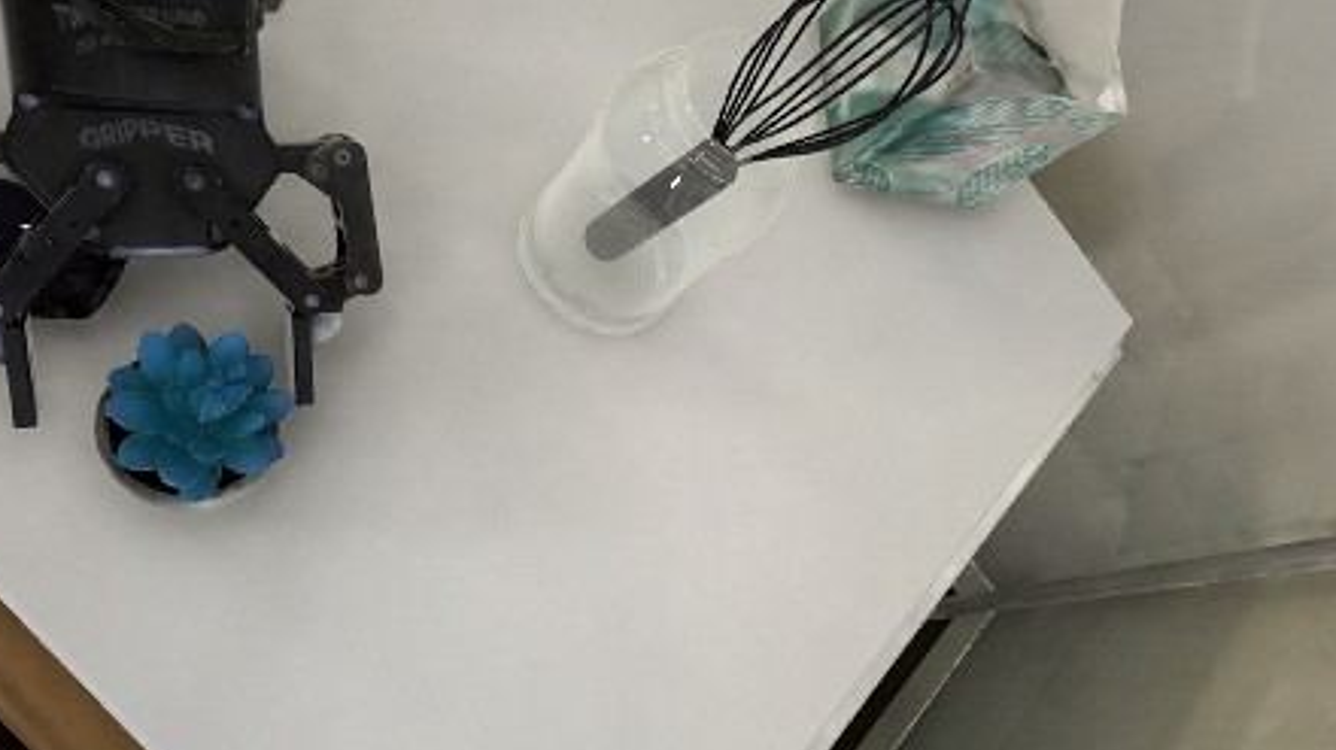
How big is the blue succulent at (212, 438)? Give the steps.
Actual size ≈ 6.0 cm
Opposite edges: (135, 361), (256, 482)
Apparent size = √((256 − 135)² + (482 − 361)²) = 171 px
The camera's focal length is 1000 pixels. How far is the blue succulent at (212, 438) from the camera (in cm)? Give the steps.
Depth = focal length × actual size / apparent size = 1000 × 6.0 / 171 = 35.1 cm
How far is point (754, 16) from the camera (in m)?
0.608
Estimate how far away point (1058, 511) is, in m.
1.190
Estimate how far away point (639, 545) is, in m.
0.492
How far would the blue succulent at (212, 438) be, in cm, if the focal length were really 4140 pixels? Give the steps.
Depth = focal length × actual size / apparent size = 4140 × 6.0 / 171 = 145.3 cm
